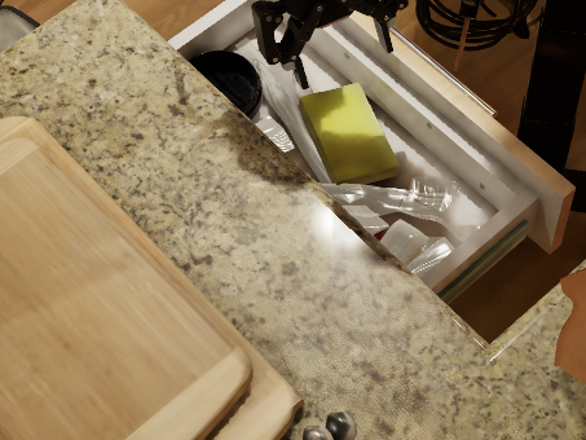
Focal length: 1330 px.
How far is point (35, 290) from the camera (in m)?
1.18
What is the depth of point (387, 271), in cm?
121.4
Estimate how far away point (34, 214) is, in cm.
121.8
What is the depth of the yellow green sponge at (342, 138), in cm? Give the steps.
True span ≈ 7.4 cm
Opposite edges: (317, 150), (378, 122)
Span in pixels = √((378 - 317)² + (150 - 122)²) = 67 px
Distance = focal length · true span / span in pixels = 1330 · 7.4 / 67 = 146.9 cm
